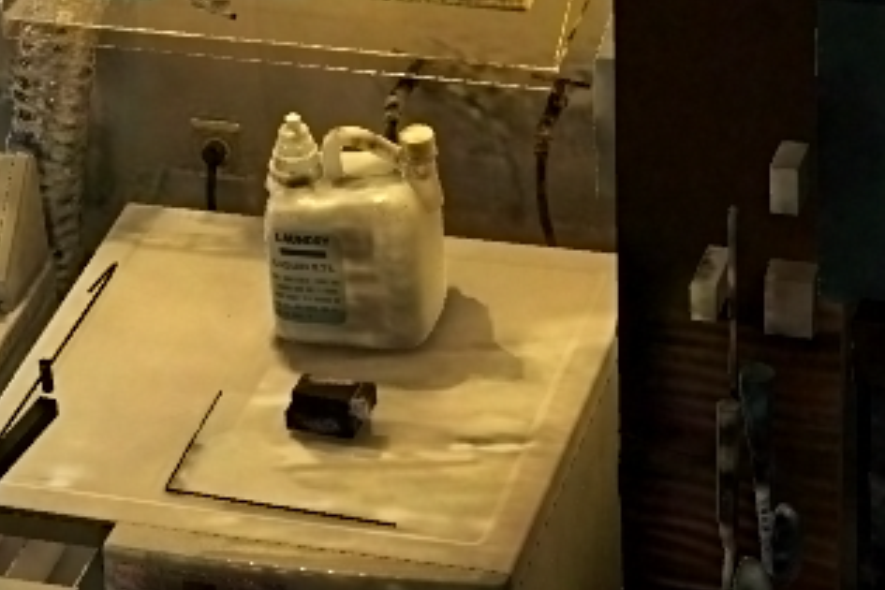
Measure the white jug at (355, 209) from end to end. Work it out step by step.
Physical span: about 26.4 cm
Edge pixels: (355, 127), (355, 345)
Apparent span = 345 - 127 = 218 px
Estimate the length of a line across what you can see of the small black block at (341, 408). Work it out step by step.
Physical span: about 9.3 cm
Edge pixels: (292, 401), (370, 412)
Apparent span = sqrt((370 - 292)^2 + (412 - 401)^2) = 79 px
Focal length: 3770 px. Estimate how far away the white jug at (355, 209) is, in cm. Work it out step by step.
Distance = focal length * physical span / apparent span = 3770 * 26.4 / 218 = 456.6 cm
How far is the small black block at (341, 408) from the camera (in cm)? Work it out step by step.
Distance = focal length * physical span / apparent span = 3770 * 9.3 / 79 = 443.8 cm
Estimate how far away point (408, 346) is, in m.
4.463
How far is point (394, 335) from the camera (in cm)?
445.1
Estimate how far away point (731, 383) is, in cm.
374.3
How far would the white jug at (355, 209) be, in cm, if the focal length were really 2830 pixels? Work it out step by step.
Distance = focal length * physical span / apparent span = 2830 * 26.4 / 218 = 342.7 cm
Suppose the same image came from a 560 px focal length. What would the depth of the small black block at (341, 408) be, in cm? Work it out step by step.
Distance = focal length * physical span / apparent span = 560 * 9.3 / 79 = 65.9 cm
